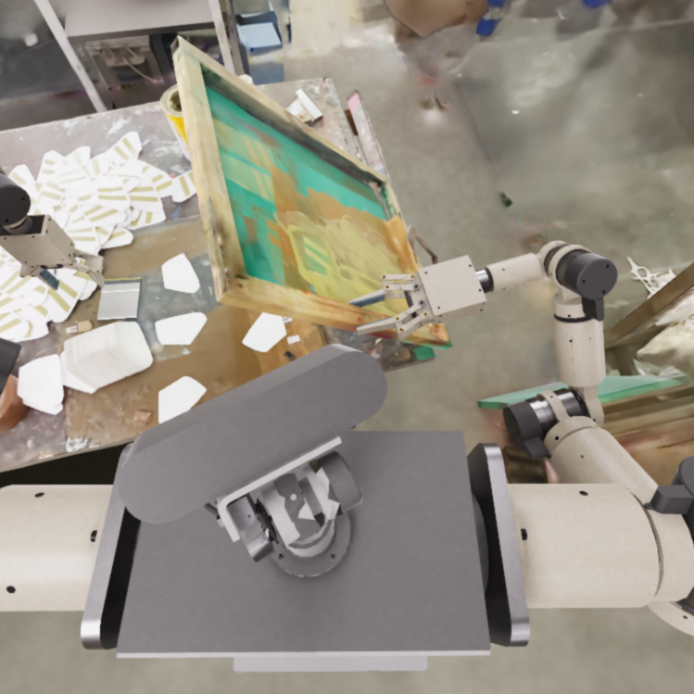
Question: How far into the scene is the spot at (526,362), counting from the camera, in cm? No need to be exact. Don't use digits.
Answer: one hundred eighty-three centimetres

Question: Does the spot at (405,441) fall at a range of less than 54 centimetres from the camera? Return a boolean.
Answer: true

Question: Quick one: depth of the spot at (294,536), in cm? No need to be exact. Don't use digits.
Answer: twenty-eight centimetres

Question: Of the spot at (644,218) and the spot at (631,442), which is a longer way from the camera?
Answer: the spot at (644,218)

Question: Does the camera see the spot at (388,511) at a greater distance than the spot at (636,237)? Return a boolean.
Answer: false

